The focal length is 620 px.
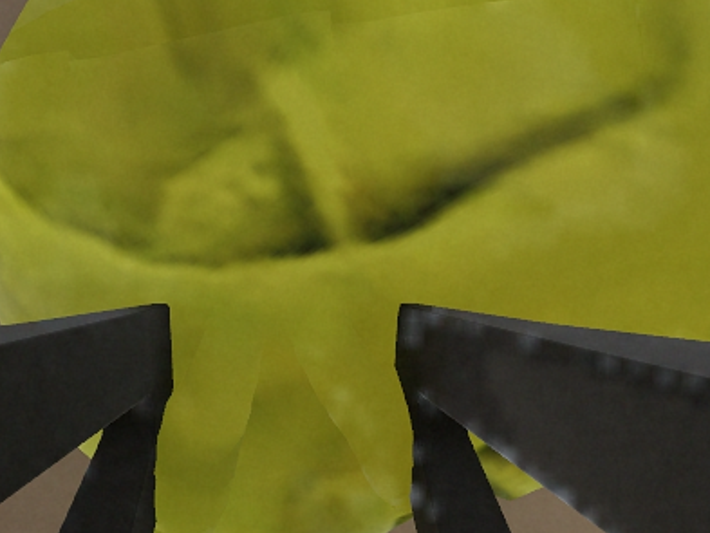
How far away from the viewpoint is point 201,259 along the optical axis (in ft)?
0.253

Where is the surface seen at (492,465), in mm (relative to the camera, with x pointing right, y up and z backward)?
(22, -32, -107)

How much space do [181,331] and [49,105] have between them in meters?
0.033

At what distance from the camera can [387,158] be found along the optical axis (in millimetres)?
80

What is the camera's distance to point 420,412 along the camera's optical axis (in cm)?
7.5

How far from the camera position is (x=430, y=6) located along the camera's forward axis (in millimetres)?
81

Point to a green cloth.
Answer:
(127, 140)

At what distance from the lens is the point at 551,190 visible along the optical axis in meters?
0.084

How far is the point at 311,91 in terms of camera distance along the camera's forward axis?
0.075 meters

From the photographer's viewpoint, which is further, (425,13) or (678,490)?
(425,13)

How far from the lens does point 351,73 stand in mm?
76

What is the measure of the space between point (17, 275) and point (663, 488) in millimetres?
79

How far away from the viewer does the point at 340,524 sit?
117 millimetres

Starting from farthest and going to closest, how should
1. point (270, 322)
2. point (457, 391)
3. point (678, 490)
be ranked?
point (270, 322), point (457, 391), point (678, 490)

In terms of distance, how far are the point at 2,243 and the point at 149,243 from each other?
2.3 centimetres

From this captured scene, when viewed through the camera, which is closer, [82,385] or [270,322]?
[82,385]

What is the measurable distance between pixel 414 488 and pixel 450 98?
0.156 ft

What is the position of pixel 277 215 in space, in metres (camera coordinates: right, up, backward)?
(-0.010, 0.007, -0.077)
